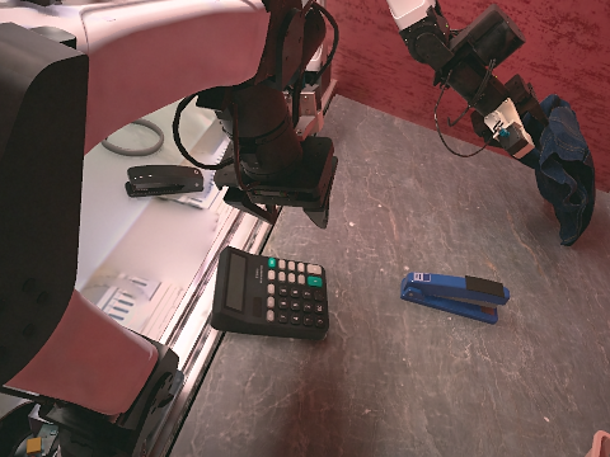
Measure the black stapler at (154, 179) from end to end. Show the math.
Actual size: about 10.4 cm
Edge pixels: (127, 182), (203, 176)
Apparent size = sqrt((203 - 127)^2 + (182 - 176)^2) = 76 px
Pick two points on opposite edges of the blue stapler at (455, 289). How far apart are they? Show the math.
Actual size: about 5.5 cm
Edge pixels: (449, 312), (459, 277)
Apparent size = sqrt((459 - 449)^2 + (312 - 277)^2) = 36 px
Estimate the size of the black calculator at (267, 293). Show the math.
Actual size: about 14.4 cm
Edge pixels: (214, 287), (327, 301)
Apparent size = sqrt((327 - 214)^2 + (301 - 287)^2) = 114 px
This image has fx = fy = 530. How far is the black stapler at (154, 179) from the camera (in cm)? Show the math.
Depth = focal length * actual size / apparent size = 530 * 10.4 / 76 = 72.5 cm
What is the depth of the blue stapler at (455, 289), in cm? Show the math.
Depth = focal length * actual size / apparent size = 530 * 5.5 / 36 = 81.0 cm
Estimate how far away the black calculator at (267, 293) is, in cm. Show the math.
Depth = focal length * actual size / apparent size = 530 * 14.4 / 114 = 66.9 cm
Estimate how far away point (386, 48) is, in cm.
114.5
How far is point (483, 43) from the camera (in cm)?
76.7
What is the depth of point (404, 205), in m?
0.937
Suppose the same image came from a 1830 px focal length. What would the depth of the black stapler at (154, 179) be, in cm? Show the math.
Depth = focal length * actual size / apparent size = 1830 * 10.4 / 76 = 250.4 cm
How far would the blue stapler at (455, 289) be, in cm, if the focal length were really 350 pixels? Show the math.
Depth = focal length * actual size / apparent size = 350 * 5.5 / 36 = 53.5 cm
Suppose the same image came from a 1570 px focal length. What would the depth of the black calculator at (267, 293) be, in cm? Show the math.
Depth = focal length * actual size / apparent size = 1570 * 14.4 / 114 = 198.3 cm
